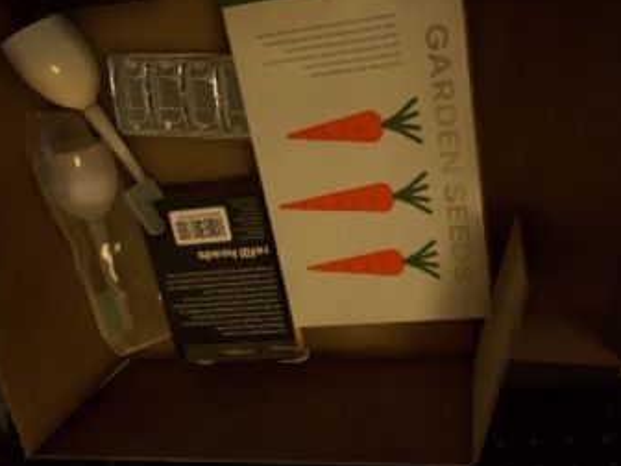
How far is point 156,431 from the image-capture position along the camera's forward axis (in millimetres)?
379

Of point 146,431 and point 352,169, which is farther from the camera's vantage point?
point 146,431

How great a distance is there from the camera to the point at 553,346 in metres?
0.374

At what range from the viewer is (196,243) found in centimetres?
39.1

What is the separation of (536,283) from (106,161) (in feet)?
0.814

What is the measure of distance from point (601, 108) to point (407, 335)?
169 mm

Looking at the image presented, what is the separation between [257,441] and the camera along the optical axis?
0.355 metres

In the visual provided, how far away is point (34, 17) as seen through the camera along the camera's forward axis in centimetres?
39.2

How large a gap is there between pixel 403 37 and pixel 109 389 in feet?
0.910

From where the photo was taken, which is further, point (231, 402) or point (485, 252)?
point (231, 402)

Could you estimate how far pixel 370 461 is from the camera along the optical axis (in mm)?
324

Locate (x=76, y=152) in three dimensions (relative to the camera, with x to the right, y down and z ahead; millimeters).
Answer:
(-124, -42, 376)

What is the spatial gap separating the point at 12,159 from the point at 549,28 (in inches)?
11.14

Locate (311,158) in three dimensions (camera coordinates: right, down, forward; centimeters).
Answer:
(0.1, -3.7, 34.2)

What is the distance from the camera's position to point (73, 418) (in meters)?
0.406

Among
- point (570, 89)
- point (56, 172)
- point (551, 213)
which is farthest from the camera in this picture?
point (56, 172)

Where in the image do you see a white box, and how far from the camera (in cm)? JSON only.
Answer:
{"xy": [365, 239], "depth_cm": 35.1}

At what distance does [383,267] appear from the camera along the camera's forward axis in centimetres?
35.5
